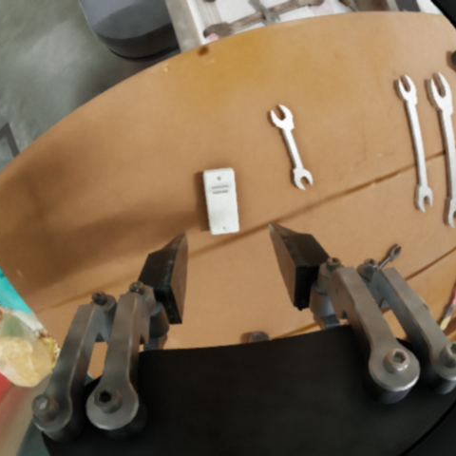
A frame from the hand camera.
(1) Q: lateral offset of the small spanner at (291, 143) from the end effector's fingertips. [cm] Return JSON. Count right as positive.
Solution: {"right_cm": 5}
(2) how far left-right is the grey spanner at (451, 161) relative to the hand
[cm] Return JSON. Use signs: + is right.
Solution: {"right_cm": 24}
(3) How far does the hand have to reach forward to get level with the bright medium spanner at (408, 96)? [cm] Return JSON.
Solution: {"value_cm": 5}
